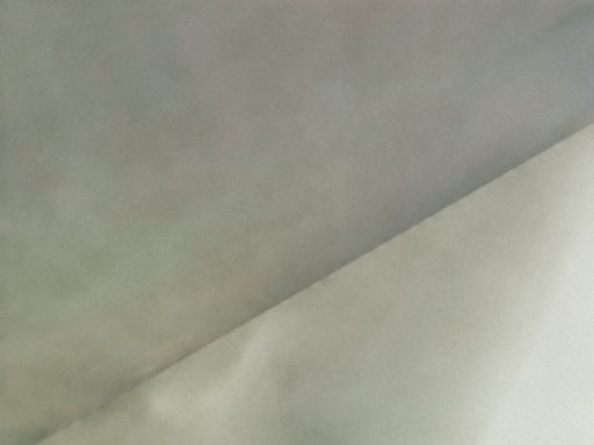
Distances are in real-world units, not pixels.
### Let me check the distance from pixel [499, 378] to pixel [131, 303]. Answer in a sentence.
The estimated distance from pixel [131, 303] to pixel [499, 378] is 0.096 m.

### depth of pixel [334, 377]
Answer in a sentence.
The distance between the lens and pixel [334, 377] is 0.149 m.

### From where this photo was taken, how far away is pixel [259, 285]? Answer in a sentence.
The distance between the lens and pixel [259, 285] is 0.142 m.

### Is pixel [364, 72] in excess of 0.044 m from the lens? (Y/N)
Y

